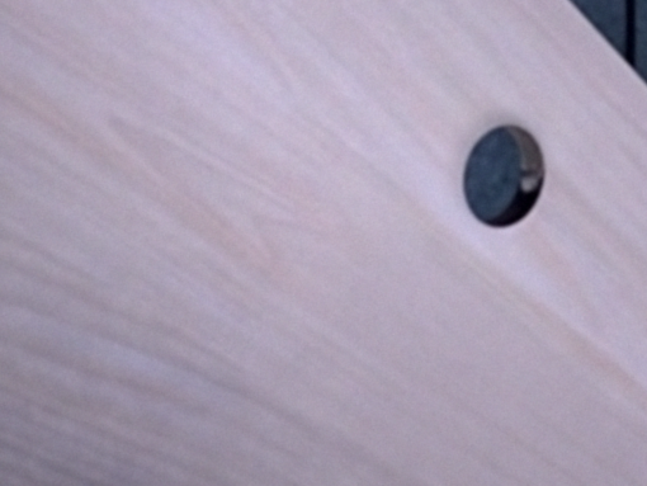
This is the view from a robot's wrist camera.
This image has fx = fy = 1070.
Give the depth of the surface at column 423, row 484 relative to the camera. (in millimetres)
Looks like 507 millimetres.

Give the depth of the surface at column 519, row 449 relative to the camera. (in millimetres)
Looks like 534 millimetres.

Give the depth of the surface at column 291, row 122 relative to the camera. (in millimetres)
Looks like 439 millimetres.

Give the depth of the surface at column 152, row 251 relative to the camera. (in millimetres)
Looks like 419 millimetres.

